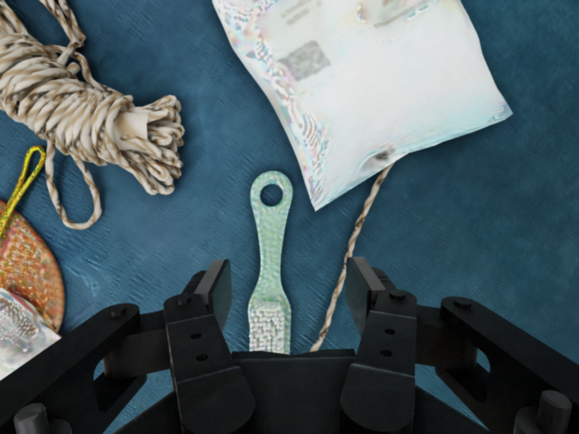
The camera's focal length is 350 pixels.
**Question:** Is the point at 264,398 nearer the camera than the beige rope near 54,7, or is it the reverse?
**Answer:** That's the point at 264,398.

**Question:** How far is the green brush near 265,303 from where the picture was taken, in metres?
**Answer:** Its depth is about 0.258 metres.

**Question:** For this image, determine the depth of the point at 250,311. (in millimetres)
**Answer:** 260 millimetres.

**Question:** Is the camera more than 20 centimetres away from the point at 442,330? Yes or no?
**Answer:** No

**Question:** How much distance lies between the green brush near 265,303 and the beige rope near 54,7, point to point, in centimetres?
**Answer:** My estimate is 23.2 centimetres.

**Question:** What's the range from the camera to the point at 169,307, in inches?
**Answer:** Around 4.3 inches.

